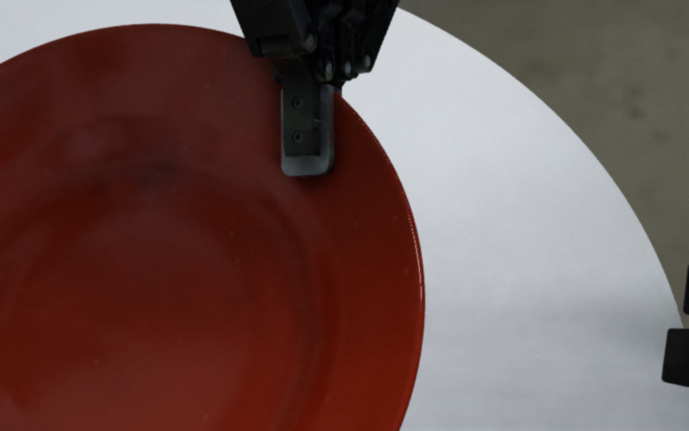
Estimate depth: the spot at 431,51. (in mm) approximately 1146 mm
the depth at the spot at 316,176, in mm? approximately 645 mm
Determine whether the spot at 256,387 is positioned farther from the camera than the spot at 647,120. no
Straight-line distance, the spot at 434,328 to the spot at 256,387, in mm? approximately 332 mm
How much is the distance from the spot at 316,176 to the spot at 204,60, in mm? approximately 74 mm
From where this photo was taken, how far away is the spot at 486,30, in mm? approximately 2343 mm
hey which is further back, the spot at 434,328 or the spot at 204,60 the spot at 434,328
